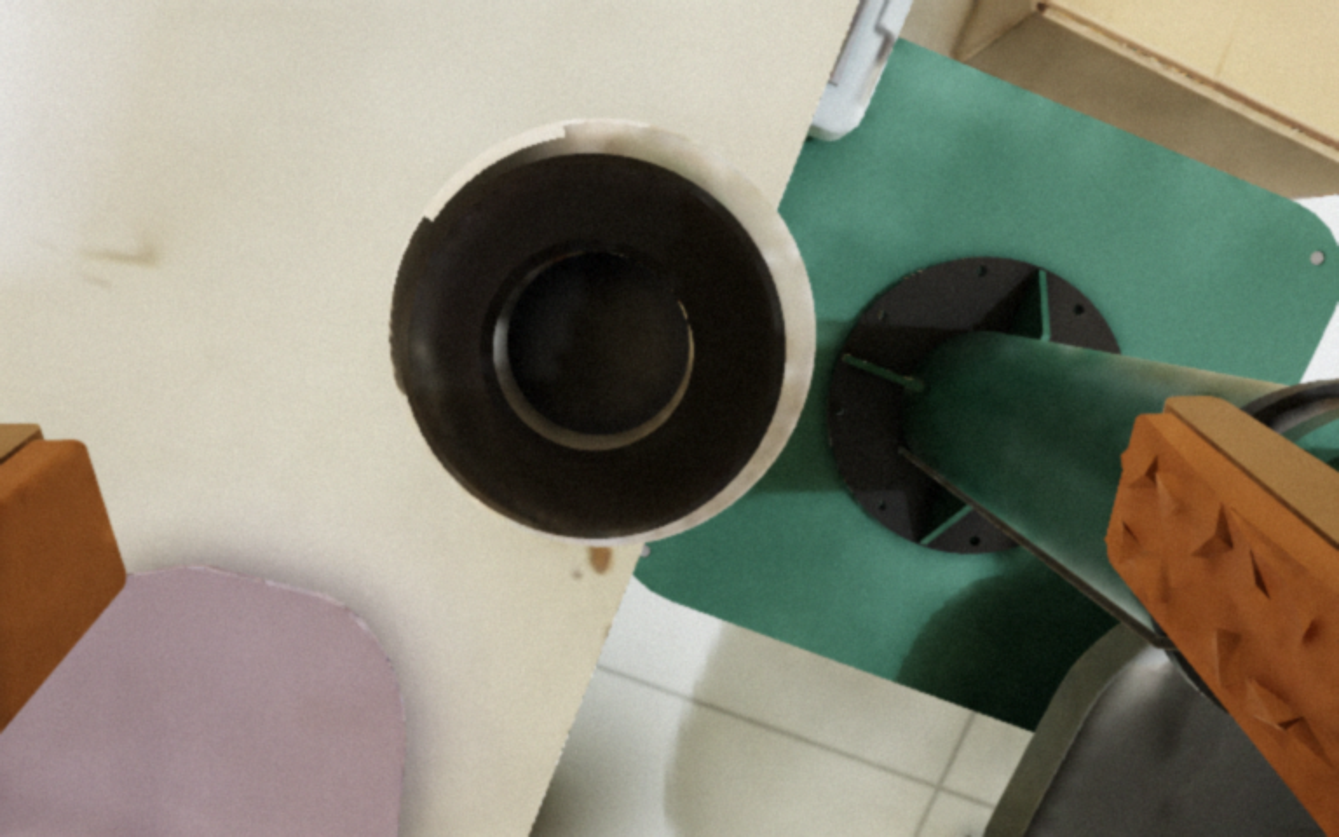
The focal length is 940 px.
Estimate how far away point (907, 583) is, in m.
0.811
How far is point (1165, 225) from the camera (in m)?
0.767
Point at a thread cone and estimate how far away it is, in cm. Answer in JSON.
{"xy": [670, 372], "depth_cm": 9.0}
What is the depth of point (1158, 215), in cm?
76.5
